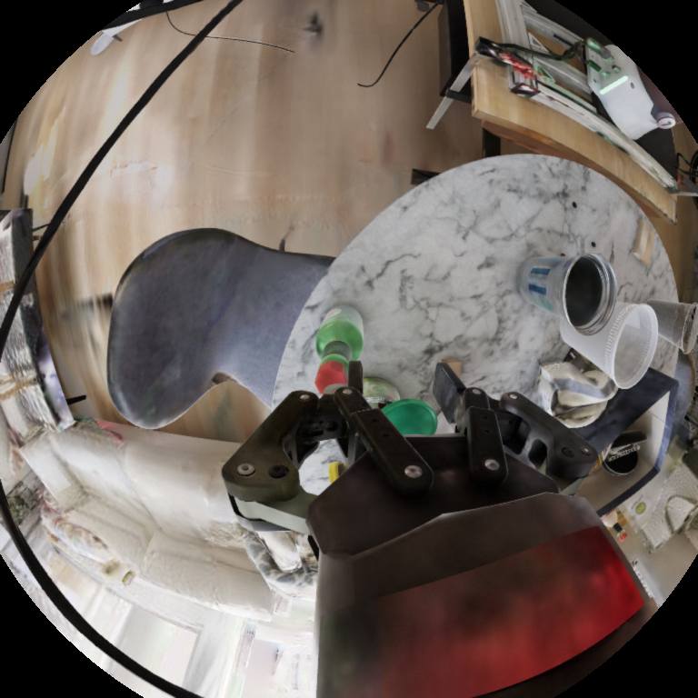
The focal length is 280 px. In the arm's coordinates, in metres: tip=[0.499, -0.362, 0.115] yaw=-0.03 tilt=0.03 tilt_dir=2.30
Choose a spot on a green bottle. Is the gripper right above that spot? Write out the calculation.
Green bottle: pixel (345, 343)
Spot straight below the gripper: (375, 311)
Offset right in the picture ~ -0.035 m
Offset up in the picture ~ -0.008 m
Picture right, in the arm's axes = (cos(yaw), sin(yaw)) = (cos(-0.03), sin(-0.03)) = (1.000, -0.030)
Picture up, in the arm's axes = (-sin(yaw), cos(yaw)) = (0.030, 1.000)
Move = offset right * picture right + offset up * picture up = -0.035 * (1.000, -0.030) + (-0.008) * (0.030, 1.000) = (-0.035, -0.007) m
Goal = tip + move = (0.499, -0.362) + (-0.035, -0.007) = (0.464, -0.369) m
Length of the move = sqrt((-0.035)**2 + (-0.007)**2) = 0.036 m
Lined up (within 0.02 m)? 0.036 >= 0.02, so no
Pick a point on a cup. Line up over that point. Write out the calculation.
Cup: pixel (592, 276)
Spot straight below the gripper: (375, 311)
Offset right in the picture ~ 0.267 m
Offset up in the picture ~ 0.085 m
Picture right, in the arm's axes = (cos(yaw), sin(yaw)) = (cos(-0.03), sin(-0.03)) = (1.000, -0.030)
Picture up, in the arm's axes = (-sin(yaw), cos(yaw)) = (0.030, 1.000)
Move = offset right * picture right + offset up * picture up = 0.267 * (1.000, -0.030) + 0.085 * (0.030, 1.000) = (0.270, 0.077) m
Goal = tip + move = (0.499, -0.362) + (0.270, 0.077) = (0.769, -0.285) m
Length of the move = sqrt(0.270**2 + 0.077**2) = 0.281 m
Lined up already (within 0.02 m)? 0.281 >= 0.02, so no
